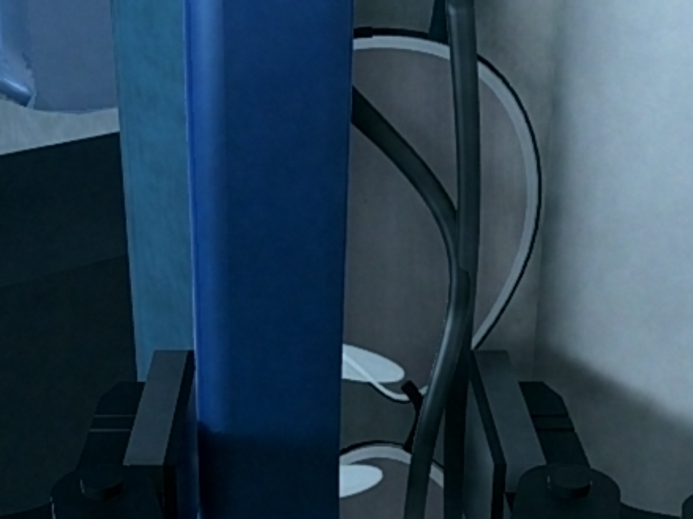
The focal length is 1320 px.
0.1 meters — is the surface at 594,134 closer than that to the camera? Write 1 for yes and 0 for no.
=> 0
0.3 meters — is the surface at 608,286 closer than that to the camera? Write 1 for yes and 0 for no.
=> 1
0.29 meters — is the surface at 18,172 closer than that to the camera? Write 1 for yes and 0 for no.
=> 0
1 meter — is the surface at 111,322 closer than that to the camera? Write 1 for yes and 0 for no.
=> 1
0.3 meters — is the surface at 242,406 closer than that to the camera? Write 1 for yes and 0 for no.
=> 1
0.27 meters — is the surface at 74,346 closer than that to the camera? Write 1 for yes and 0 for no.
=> 0
